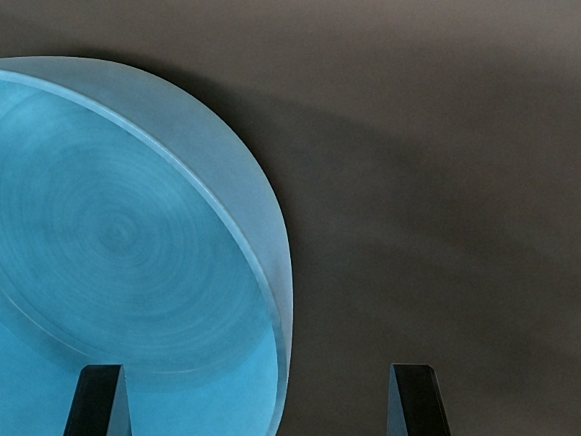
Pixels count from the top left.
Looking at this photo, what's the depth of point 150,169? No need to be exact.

0.21 m

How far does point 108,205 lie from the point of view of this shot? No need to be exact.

0.22 m

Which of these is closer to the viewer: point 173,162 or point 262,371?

point 173,162

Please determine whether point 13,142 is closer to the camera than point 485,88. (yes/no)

no

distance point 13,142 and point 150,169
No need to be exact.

0.04 m

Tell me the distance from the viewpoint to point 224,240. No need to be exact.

0.22 m

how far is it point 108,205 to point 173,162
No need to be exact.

0.07 m

